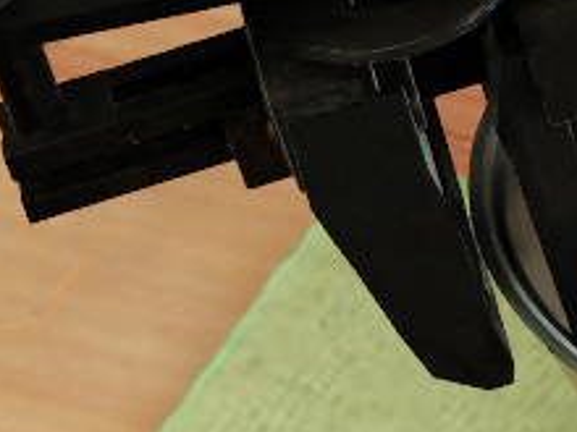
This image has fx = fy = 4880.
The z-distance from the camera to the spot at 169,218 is 66.7 centimetres.
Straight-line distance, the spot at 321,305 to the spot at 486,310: 9.8 centimetres.
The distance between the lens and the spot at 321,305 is 63.9 centimetres.
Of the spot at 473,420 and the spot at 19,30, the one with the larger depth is the spot at 473,420.
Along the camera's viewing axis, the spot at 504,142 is 53.1 centimetres out.
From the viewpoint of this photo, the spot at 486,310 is 54.3 centimetres away.
